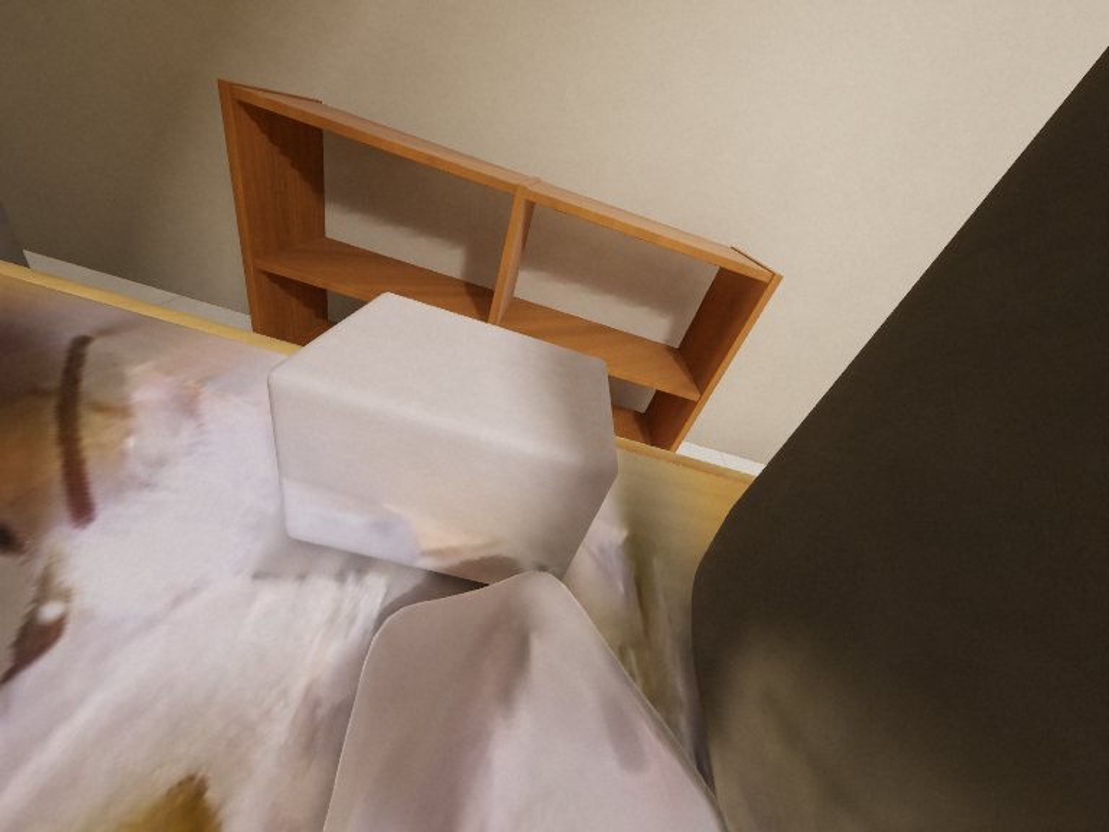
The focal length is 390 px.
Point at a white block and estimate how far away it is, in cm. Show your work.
Position in the image: (452, 460)
Edge pixels: (268, 398), (615, 478)
Span in the image = √((615 - 268)² + (478 - 398)²) = 356 px
Actual span ≈ 12.7 cm
Depth = focal length · actual span / span in the image = 390 · 12.7 / 356 = 13.9 cm
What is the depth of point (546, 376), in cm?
19.0
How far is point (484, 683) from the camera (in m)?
0.103
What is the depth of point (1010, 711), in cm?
7.4
